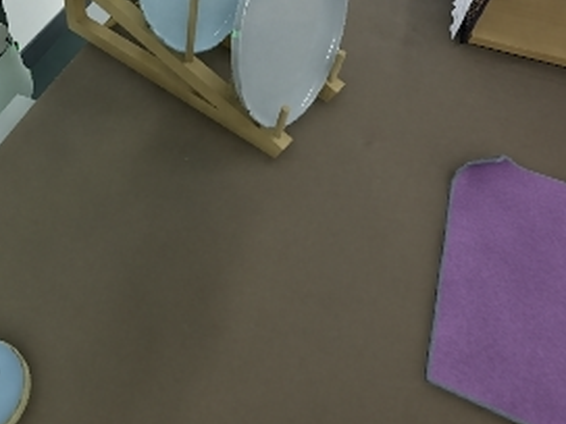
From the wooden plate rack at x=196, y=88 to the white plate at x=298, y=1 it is 126 mm.
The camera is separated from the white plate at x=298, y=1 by 448 mm.
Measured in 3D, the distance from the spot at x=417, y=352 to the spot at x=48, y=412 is 273 mm.
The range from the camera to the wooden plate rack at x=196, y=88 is 474 mm.
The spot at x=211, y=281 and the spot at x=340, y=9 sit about 307 mm from each other.
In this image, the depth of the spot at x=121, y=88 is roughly 490 mm.
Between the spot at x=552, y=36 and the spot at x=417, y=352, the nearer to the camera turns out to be the spot at x=417, y=352.
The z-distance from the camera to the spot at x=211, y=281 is 401 mm.
